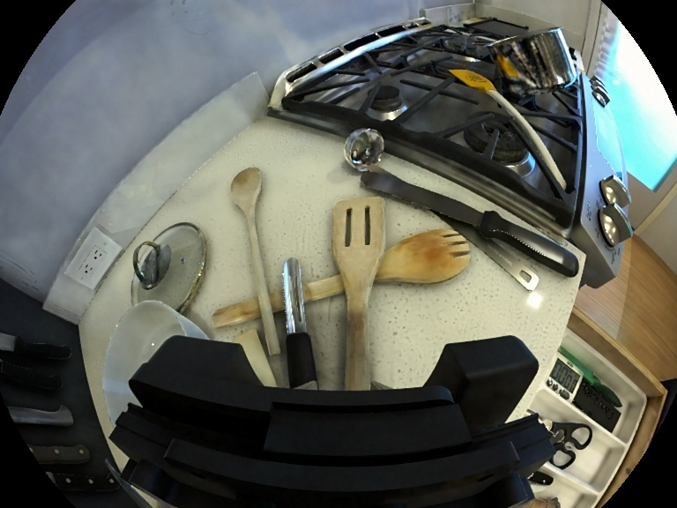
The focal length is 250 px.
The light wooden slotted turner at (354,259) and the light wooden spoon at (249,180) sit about 235 millimetres from each other.
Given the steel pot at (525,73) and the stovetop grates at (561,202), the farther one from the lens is the steel pot.
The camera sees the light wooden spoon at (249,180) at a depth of 369 millimetres.
